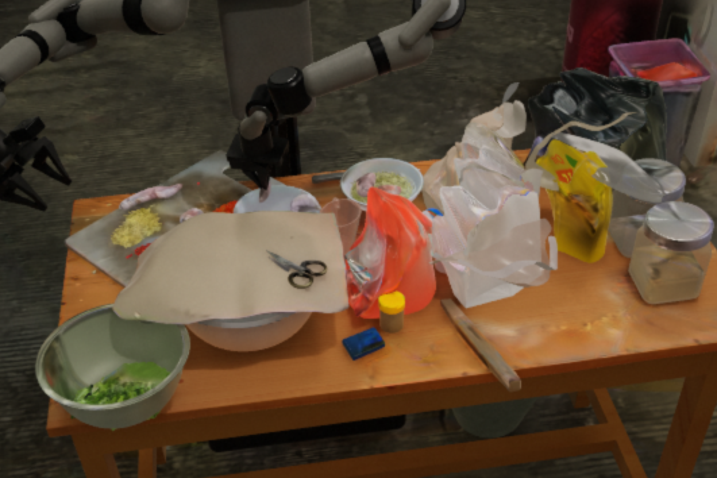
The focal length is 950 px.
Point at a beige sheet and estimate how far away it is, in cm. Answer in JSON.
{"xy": [199, 250], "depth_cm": 160.2}
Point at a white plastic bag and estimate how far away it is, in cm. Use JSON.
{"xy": [488, 241], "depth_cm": 160.3}
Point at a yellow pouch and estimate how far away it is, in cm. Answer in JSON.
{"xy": [570, 193], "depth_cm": 167.0}
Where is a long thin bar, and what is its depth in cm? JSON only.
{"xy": [480, 349], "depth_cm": 155.2}
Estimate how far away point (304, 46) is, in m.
1.800
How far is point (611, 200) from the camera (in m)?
1.661
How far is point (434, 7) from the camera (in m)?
1.532
